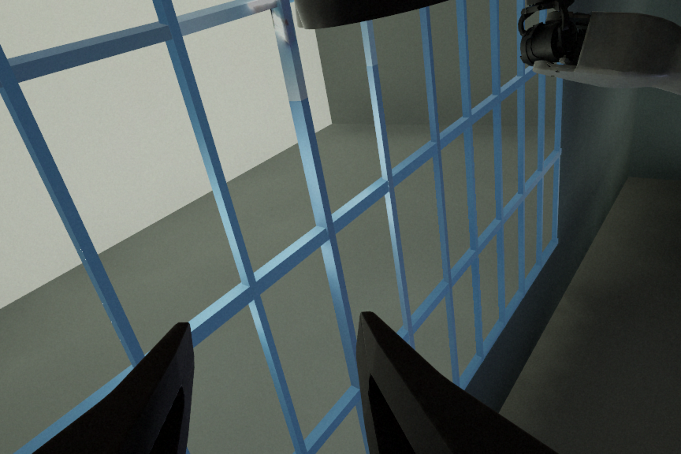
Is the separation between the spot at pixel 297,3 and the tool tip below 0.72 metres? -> yes
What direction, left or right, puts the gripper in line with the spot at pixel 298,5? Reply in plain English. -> Going by the photo, right.
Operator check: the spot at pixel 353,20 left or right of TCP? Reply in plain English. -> I'd say right.
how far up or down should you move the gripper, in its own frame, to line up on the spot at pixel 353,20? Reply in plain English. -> The gripper should go 0.036 metres up.
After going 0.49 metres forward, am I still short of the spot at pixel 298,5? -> no
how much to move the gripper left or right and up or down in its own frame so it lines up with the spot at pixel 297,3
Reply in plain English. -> Move 0.021 metres right and 0.042 metres up.
